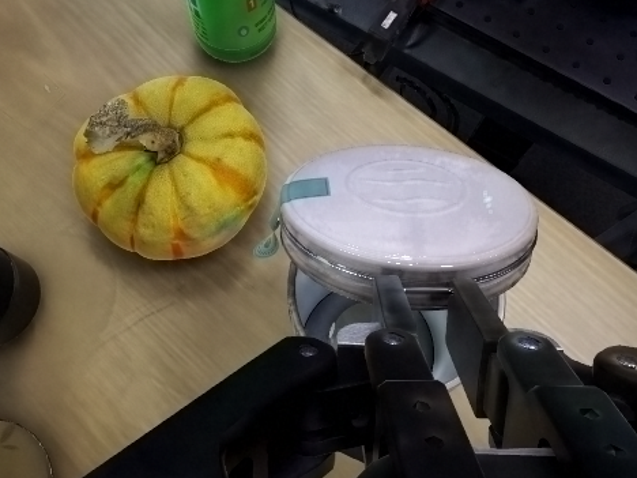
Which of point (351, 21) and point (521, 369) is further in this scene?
point (351, 21)

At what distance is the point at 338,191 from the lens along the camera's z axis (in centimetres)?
20.4

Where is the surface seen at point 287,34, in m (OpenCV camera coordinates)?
(-0.025, -0.169, 0.457)

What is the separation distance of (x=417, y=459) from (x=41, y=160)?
0.42 metres

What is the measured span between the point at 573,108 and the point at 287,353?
1.300 ft

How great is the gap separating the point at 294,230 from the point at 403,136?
262 millimetres

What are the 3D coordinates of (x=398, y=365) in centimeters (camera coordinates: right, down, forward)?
(1.6, 2.5, 11.6)

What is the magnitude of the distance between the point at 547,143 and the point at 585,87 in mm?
49

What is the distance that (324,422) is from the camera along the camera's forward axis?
0.12 m

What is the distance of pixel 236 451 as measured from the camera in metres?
0.10

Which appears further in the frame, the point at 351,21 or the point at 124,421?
the point at 351,21

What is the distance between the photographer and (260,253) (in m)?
0.22

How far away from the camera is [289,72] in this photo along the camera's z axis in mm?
447

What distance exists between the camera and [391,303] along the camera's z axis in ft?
0.49

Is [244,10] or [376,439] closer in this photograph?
[376,439]

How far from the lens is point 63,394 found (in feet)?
1.24

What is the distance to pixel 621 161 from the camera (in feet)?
1.39
